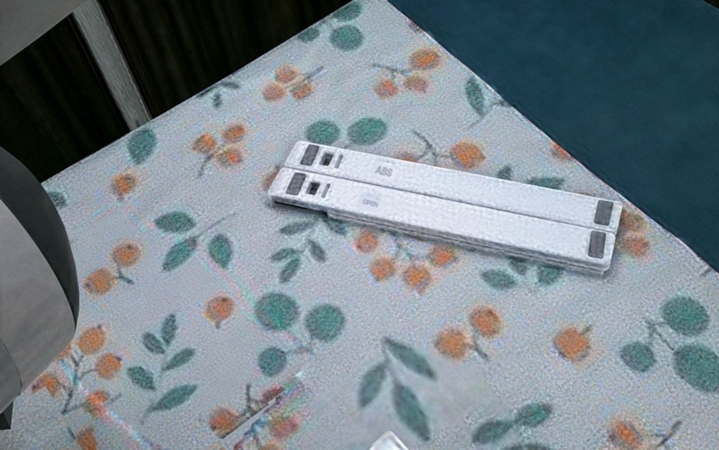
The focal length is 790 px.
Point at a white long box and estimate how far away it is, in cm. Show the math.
Location: (360, 194)
Edge pixels: (280, 168), (615, 240)
Span in pixels = √((615 − 280)² + (240 − 168)²) = 343 px
Actual span ≈ 26.5 cm
Depth = focal length × actual span / span in pixels = 790 × 26.5 / 343 = 61.0 cm
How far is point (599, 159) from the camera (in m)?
0.64
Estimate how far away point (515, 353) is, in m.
0.54
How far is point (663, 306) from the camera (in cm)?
55.3
